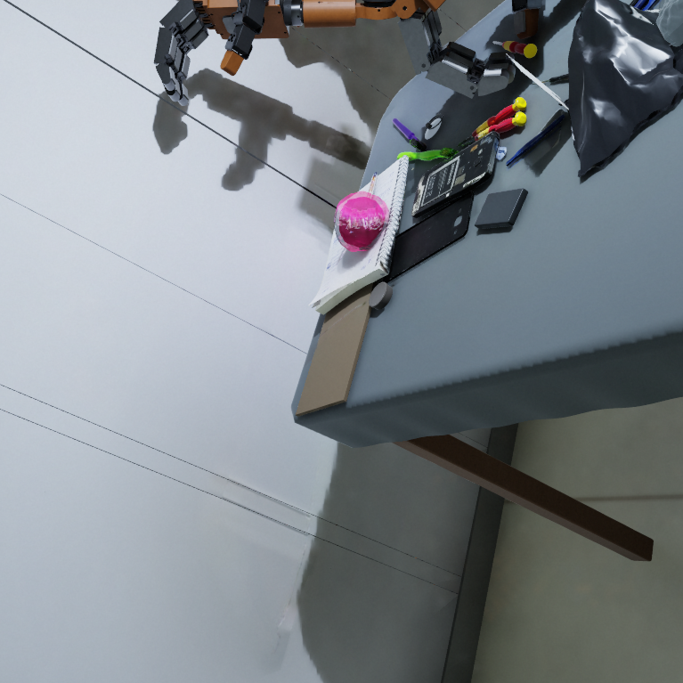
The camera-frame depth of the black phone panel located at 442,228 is 36.0 inches.
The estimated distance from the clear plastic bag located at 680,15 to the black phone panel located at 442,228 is 13.0 inches.
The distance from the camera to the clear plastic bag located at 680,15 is 27.1 inches.
